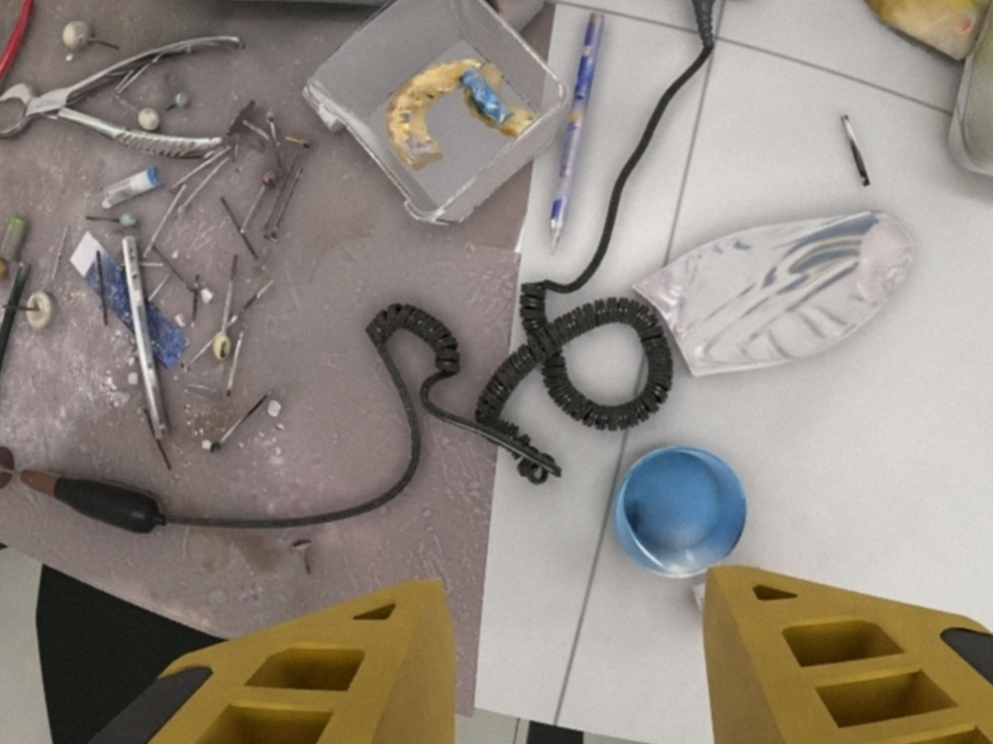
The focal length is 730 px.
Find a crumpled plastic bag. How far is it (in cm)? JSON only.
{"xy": [750, 275], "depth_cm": 33.5}
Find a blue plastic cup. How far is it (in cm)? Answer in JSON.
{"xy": [680, 525], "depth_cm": 36.0}
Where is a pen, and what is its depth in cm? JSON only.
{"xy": [577, 116], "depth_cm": 34.3}
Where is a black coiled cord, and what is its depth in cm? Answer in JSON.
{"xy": [516, 369], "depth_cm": 33.5}
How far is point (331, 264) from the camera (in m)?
0.355
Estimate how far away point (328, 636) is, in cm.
7.1
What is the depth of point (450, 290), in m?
0.356
